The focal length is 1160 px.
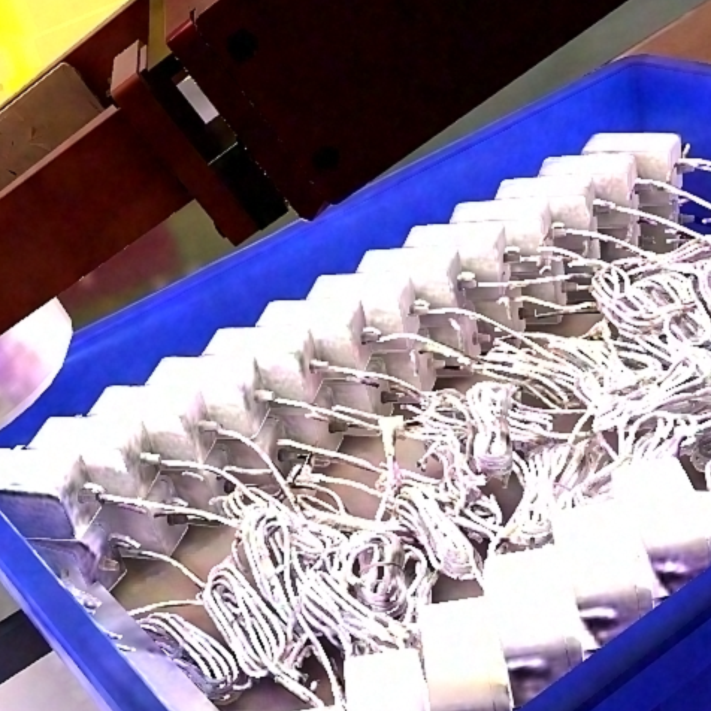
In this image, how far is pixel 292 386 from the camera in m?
0.580

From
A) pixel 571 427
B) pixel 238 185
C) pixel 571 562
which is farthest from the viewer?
pixel 571 427

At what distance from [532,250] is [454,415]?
0.123 metres

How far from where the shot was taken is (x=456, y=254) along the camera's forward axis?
0.624 m

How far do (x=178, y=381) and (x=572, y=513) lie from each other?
219mm

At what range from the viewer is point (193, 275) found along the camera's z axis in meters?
0.615

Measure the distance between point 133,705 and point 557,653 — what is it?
5.36 inches

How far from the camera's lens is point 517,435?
541 mm

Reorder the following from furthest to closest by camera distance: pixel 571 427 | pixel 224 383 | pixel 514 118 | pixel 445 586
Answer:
pixel 514 118, pixel 571 427, pixel 224 383, pixel 445 586

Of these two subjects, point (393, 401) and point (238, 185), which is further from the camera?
point (393, 401)

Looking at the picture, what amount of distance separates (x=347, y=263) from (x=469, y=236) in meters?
0.071

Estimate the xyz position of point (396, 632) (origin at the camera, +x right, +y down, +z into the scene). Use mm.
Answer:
(16, 107, 446)

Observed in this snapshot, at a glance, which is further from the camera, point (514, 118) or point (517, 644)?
point (514, 118)

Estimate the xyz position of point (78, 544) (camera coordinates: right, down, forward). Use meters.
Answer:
(-0.128, 0.087, 0.527)

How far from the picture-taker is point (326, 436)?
596mm

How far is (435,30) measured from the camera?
205 millimetres

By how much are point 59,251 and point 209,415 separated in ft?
1.095

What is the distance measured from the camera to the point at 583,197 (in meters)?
0.654

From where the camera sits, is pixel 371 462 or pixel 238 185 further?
pixel 371 462

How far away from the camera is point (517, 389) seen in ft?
1.898

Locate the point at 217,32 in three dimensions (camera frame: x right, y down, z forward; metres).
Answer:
(-0.024, -0.055, 0.199)

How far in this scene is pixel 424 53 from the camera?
0.206 m

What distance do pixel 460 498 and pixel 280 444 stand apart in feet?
0.361
